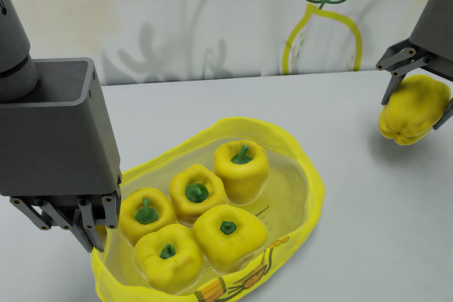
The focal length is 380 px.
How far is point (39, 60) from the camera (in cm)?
24.2
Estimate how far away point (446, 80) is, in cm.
63.0
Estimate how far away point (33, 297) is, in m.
0.476
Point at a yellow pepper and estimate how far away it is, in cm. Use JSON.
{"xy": [405, 115], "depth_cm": 47.4}
